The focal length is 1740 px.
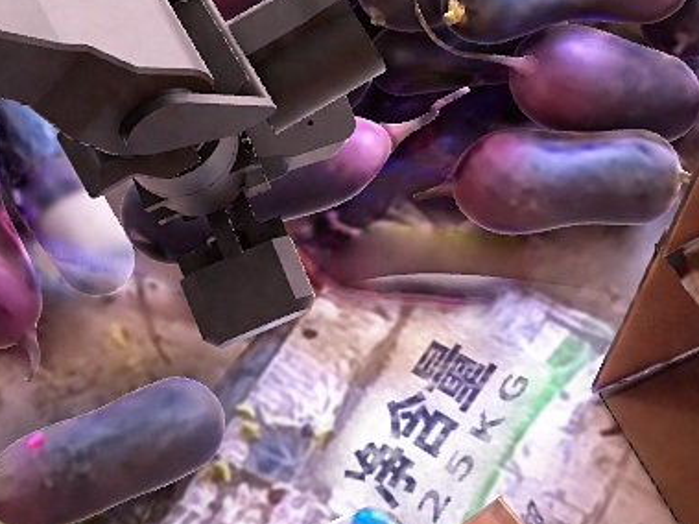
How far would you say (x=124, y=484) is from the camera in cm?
95.8

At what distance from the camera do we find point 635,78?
1069 millimetres

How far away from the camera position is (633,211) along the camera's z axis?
1059 mm

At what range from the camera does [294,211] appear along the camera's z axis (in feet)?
3.258

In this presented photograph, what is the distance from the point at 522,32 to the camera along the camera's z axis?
1.048m

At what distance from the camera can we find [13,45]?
2.199ft

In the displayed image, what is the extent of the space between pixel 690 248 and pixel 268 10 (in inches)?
9.60

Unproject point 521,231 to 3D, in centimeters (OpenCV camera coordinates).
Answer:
(10.4, -1.9, 105.9)

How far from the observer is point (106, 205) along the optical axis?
3.420 feet

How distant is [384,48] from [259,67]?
314mm

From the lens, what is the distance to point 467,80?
3.633ft

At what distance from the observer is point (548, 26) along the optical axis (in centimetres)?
107.1

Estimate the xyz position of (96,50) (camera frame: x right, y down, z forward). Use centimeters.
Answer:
(-10.2, -8.5, 69.9)

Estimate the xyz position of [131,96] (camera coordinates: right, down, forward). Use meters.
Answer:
(-0.090, -0.068, 0.721)
